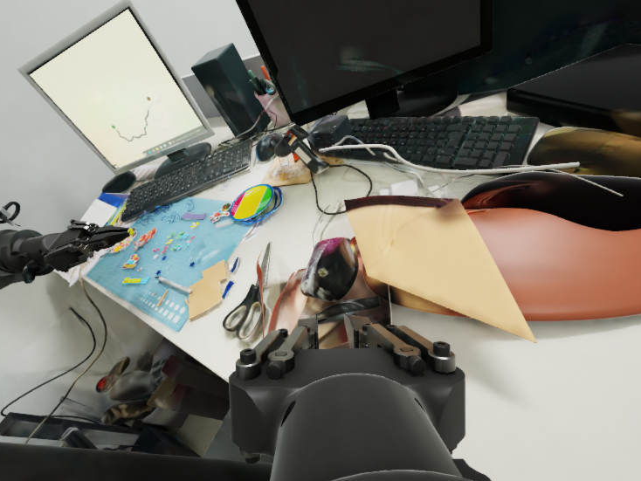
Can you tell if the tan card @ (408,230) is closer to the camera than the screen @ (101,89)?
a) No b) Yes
b
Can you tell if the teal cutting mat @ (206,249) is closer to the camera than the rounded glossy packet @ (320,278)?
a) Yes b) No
b
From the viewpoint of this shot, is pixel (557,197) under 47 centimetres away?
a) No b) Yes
b
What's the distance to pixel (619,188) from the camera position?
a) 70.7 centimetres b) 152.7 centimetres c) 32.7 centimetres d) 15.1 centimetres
c
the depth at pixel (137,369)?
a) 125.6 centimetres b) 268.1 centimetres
a
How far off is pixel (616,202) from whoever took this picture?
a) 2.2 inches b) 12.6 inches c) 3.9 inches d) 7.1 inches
b
